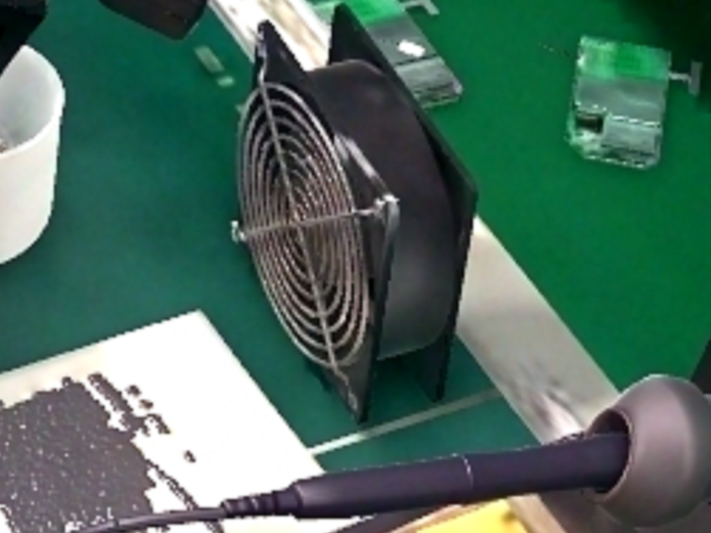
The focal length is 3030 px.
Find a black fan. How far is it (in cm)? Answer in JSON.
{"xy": [307, 225], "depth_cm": 122.7}
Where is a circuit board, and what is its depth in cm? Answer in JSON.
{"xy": [604, 106], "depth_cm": 143.8}
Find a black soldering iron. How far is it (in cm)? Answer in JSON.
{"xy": [502, 480], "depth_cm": 101.2}
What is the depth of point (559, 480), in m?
1.023
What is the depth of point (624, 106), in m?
1.440
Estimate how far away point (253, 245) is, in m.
1.290
